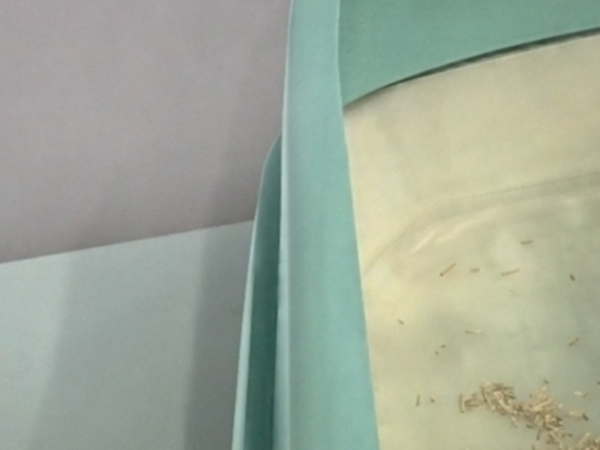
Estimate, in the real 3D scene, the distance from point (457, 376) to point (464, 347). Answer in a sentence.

Point (464, 347) lies at a distance from point (457, 376) of about 1.8 centimeters.

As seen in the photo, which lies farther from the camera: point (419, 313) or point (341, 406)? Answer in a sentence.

Seen from the camera, of point (419, 313) and point (341, 406) the further one is point (419, 313).

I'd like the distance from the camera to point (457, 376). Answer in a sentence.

In this image, the depth of point (457, 376) is roughly 43.2 centimeters.

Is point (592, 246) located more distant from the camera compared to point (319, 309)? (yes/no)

Yes

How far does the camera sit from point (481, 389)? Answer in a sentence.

Seen from the camera, point (481, 389) lies at a depth of 42.3 centimeters.

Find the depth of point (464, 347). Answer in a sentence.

The image puts point (464, 347) at a depth of 44.6 centimeters.

